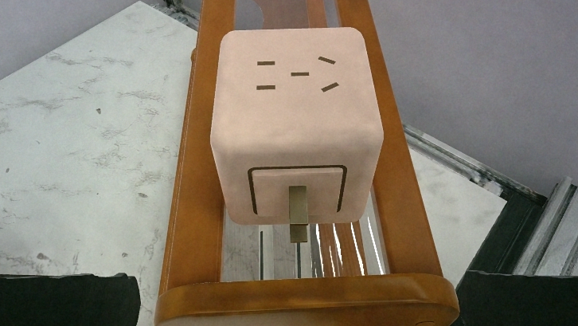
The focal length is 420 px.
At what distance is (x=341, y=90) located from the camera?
0.144 metres

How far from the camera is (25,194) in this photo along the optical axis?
0.535 m

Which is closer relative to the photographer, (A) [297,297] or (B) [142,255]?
(A) [297,297]

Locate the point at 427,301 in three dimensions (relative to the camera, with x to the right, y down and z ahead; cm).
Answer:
(4.5, 4.6, 13.9)

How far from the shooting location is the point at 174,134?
59.3 centimetres

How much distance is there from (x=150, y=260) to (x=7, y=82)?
41.3cm

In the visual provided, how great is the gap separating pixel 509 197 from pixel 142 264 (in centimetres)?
45.9

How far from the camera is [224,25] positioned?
0.255m

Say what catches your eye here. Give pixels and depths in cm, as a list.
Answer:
- beige socket cube [268, 164]: 14.1 cm

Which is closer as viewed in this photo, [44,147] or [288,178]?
[288,178]

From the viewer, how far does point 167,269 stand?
0.997 feet

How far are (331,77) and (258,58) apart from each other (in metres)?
0.028

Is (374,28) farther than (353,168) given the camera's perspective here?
Yes

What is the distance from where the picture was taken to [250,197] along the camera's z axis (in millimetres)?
157

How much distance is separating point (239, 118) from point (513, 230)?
479mm

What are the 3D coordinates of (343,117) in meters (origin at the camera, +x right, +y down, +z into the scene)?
(0.018, -0.015, 0.137)

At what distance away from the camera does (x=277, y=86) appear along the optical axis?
146mm

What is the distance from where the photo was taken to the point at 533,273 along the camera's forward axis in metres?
0.473
